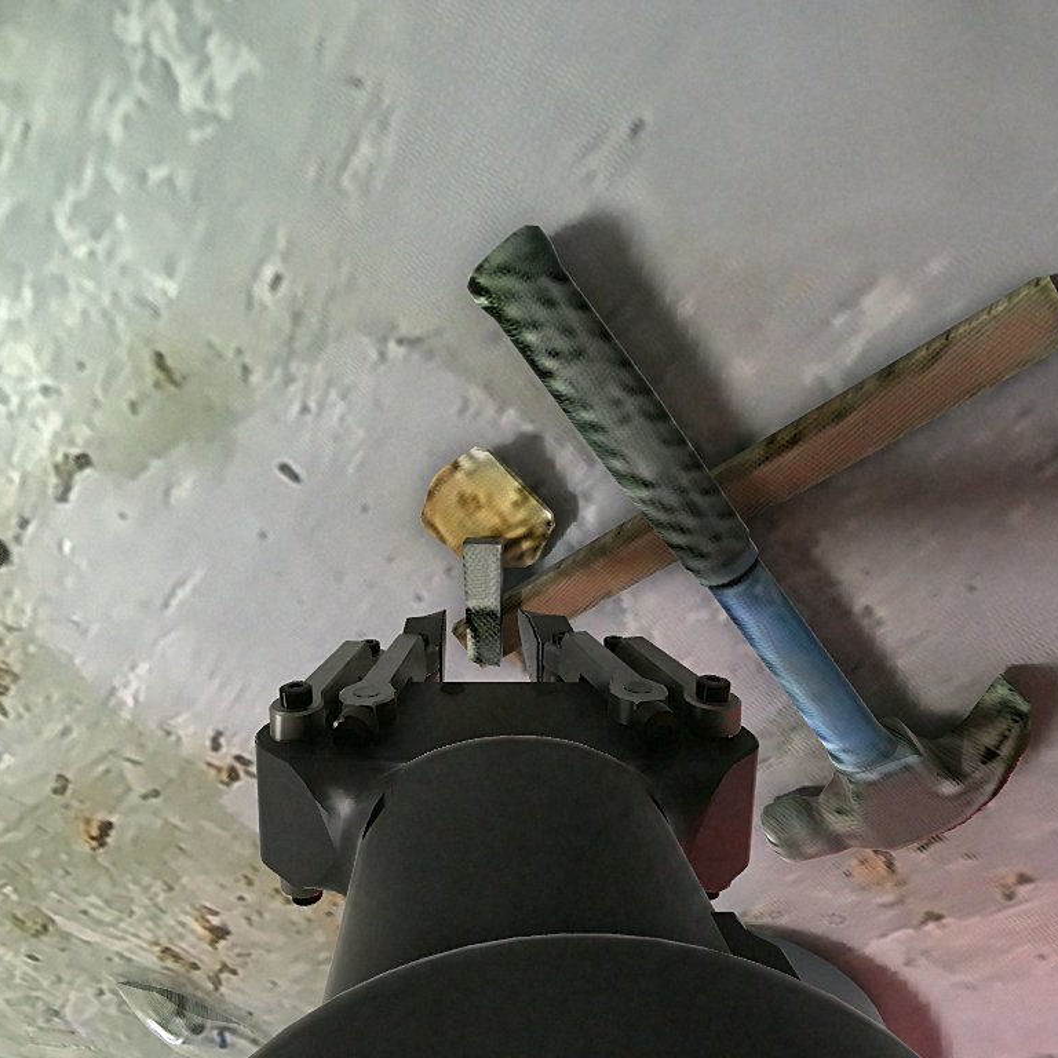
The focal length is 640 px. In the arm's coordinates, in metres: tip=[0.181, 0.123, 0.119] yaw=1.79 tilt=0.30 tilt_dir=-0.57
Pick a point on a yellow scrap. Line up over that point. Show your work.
Yellow scrap: pixel (478, 486)
Where the gripper would land: (494, 582)
Offset right in the image ≈ -0.006 m
Offset up in the image ≈ 0.040 m
Image right, in the arm's axes = (cos(yaw), sin(yaw)) = (cos(1.79), sin(1.79)) = (-0.217, 0.976)
Image up, in the arm's axes = (-sin(yaw), cos(yaw)) = (-0.976, -0.217)
Move = offset right * image right + offset up * image up = -0.006 * (-0.217, 0.976) + 0.040 * (-0.976, -0.217) = (-0.038, -0.015) m
Target = tip + move = (0.181, 0.123) + (-0.038, -0.015) = (0.143, 0.108) m
Distance to move = sqrt((-0.038)^2 + (-0.015)^2) = 0.041 m
Lined up before moving (within 0.02 m)? 0.041 >= 0.02, so no
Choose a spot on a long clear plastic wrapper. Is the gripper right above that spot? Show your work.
Long clear plastic wrapper: pixel (212, 1036)
Where the gripper would land: (494, 582)
Offset right in the image ≈ -0.190 m
Offset up in the image ≈ -0.354 m
Image right, in the arm's axes = (cos(yaw), sin(yaw)) = (cos(1.79), sin(1.79)) = (-0.217, 0.976)
Image up, in the arm's axes = (-sin(yaw), cos(yaw)) = (-0.976, -0.217)
Move = offset right * image right + offset up * image up = -0.190 * (-0.217, 0.976) + (-0.354) * (-0.976, -0.217) = (0.387, -0.109) m
Target = tip + move = (0.181, 0.123) + (0.387, -0.109) = (0.568, 0.014) m
Distance to move = sqrt(0.387^2 + (-0.109)^2) = 0.402 m
Lined up (within 0.02 m)? 0.402 >= 0.02, so no
